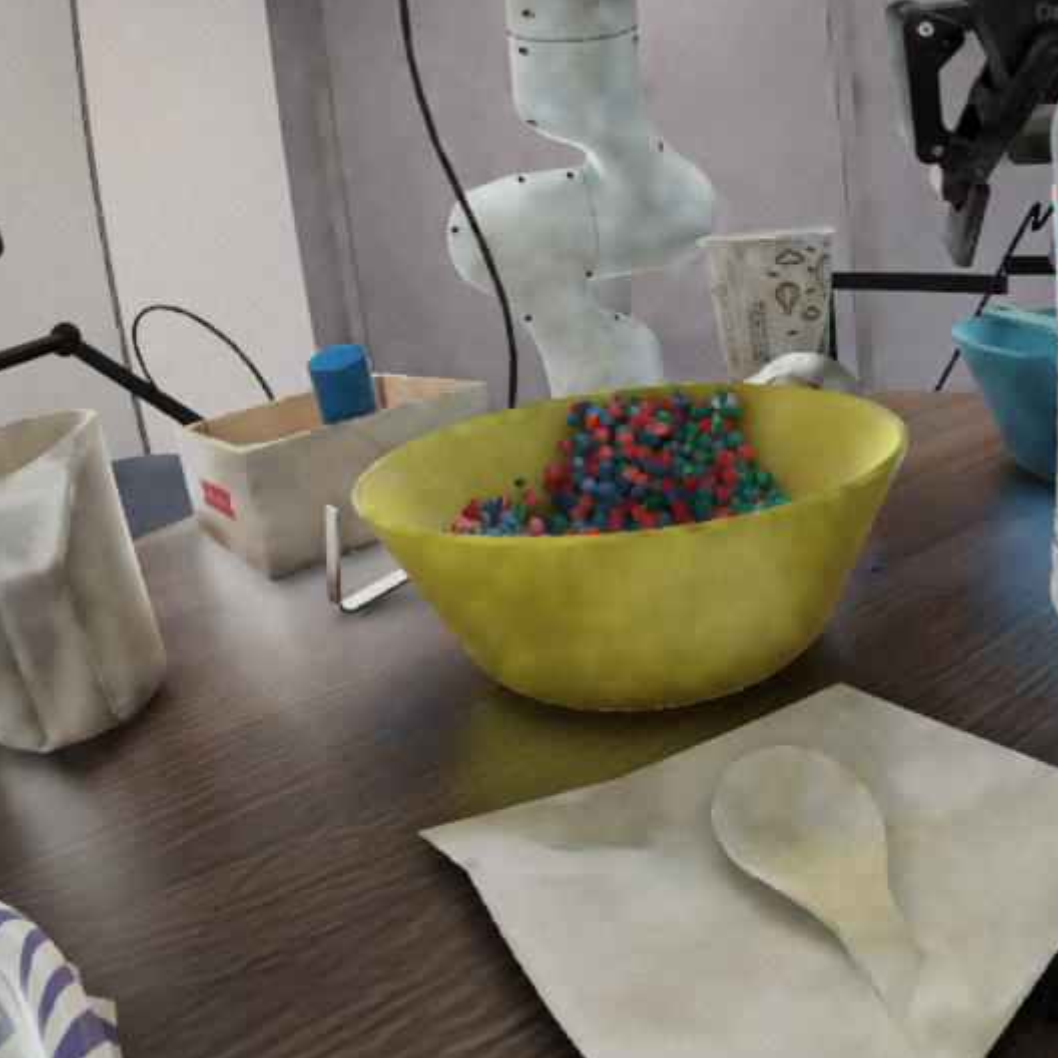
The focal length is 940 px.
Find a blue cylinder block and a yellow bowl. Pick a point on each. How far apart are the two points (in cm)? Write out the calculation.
Blue cylinder block: at (337, 365), depth ~ 41.2 cm
Yellow bowl: at (548, 596), depth ~ 23.2 cm
Gap in the image plane ~ 14.6 cm
Depth gap = 41.2 - 23.2 = 18.0 cm
Distance = sqrt(gap in the image plane**2 + depth gap**2) = sqrt(14.6**2 + 18.0**2) = 23.2 cm
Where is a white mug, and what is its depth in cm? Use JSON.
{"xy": [43, 548], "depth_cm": 24.0}
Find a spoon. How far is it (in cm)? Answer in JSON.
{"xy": [784, 826], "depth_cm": 20.7}
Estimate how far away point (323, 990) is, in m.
0.179
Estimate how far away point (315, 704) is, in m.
0.300
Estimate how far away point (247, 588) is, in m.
0.412
